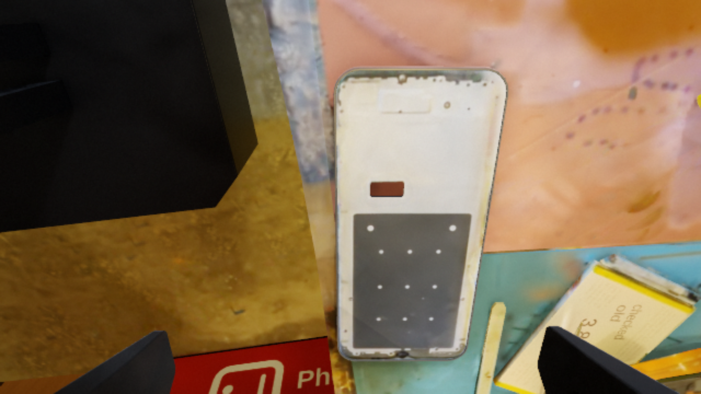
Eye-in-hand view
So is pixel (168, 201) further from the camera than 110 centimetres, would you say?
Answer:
No
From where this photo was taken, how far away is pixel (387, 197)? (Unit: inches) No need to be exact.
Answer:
About 7 inches.
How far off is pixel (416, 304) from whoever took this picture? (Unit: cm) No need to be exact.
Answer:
21 centimetres.
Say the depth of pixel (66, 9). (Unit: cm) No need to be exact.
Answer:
68 centimetres.
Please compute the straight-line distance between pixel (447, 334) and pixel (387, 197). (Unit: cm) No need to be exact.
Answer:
9 centimetres or so.
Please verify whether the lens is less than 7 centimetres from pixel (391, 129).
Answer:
No
